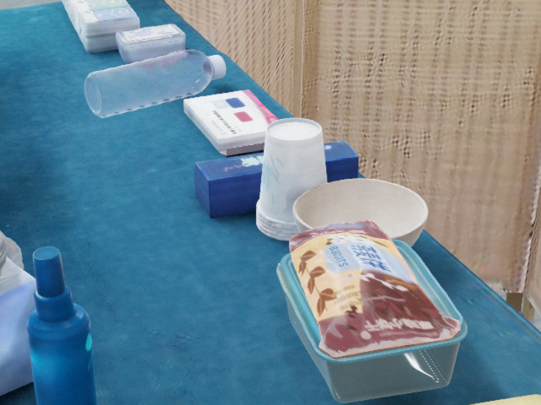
**Camera distance of point column 354, row 294 in inches? No need to be exact.**
~28 inches.

**Is the snack bag at column 351, row 298 nearer to the point the photo was taken from than the clear plastic bottle at column 103, row 85?**
Yes.

**Compute the depth of point column 428, row 297 in camera coordinates. [inches] No need to be exact.**
~29 inches.

**From where the camera is, is point column 216, row 74 the more distant one compared to the small blue bottle at column 68, row 353?**
Yes.

**Calculate the distance from point column 216, row 74 to the snack bag at column 351, row 298. [inches] No need to be exact.**
~25 inches.

